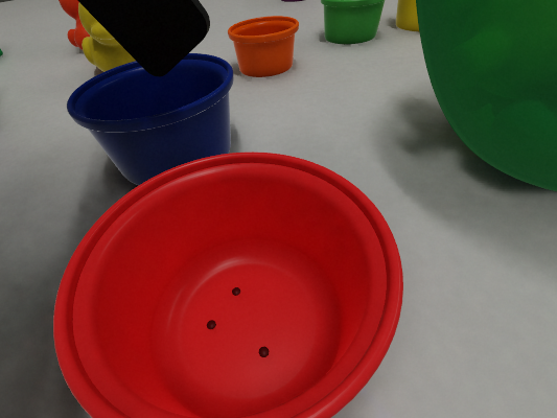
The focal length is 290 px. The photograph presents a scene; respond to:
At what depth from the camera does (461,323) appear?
89mm

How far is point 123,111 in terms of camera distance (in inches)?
6.20

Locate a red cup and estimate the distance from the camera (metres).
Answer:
(274, 254), 0.104 metres

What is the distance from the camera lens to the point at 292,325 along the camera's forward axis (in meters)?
0.088

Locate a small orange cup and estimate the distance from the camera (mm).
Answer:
[274,48], 213 mm

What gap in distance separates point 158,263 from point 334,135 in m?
0.117

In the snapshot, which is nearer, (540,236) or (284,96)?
(540,236)

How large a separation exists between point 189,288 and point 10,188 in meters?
0.129

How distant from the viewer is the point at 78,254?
2.46 inches

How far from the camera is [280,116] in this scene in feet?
0.598

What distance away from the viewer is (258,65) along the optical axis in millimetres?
221

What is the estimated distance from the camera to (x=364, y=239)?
0.067m

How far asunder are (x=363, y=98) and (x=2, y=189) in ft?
0.703

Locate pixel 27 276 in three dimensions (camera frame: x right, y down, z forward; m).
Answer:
(-0.097, 0.026, 0.106)

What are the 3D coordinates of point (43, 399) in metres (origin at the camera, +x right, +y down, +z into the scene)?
(-0.066, 0.053, 0.077)

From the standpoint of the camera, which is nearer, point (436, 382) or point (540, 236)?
point (436, 382)

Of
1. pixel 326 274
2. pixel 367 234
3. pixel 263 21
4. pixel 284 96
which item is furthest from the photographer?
pixel 263 21

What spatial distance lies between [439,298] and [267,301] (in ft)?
0.174

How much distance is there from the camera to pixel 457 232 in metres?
0.112
